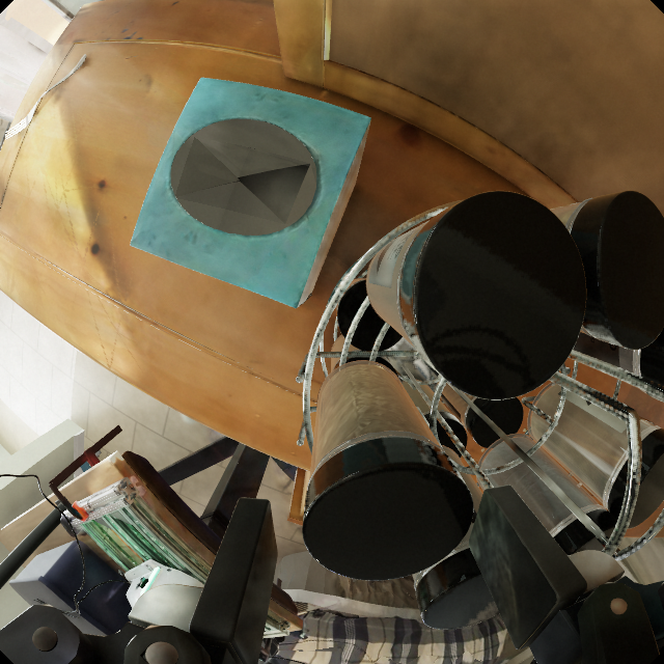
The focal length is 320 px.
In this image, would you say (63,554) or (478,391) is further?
(63,554)

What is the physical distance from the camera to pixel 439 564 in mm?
84

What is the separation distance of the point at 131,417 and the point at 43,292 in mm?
1230

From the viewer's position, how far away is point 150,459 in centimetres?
130.9

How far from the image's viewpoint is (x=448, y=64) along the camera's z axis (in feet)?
0.527

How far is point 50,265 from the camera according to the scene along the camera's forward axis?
282 mm

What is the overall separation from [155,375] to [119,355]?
0.170 ft

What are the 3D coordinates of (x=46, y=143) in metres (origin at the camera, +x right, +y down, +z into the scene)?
(-0.391, -0.257, 0.250)

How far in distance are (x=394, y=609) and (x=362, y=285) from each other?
177.3 cm

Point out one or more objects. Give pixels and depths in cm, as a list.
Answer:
- wire spice rack (413,367): 29.3 cm
- teal tissue box (228,204): 15.2 cm

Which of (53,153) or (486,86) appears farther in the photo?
(53,153)

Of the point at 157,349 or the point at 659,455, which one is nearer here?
the point at 659,455

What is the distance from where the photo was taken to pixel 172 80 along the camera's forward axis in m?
0.244

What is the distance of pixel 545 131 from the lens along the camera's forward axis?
0.565ft

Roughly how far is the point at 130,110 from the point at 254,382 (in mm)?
347

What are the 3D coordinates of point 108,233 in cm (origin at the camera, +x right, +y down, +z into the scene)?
(-24.6, -10.8, 27.7)

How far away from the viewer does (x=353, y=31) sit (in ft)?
0.529

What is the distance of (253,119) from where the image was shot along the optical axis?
0.467ft
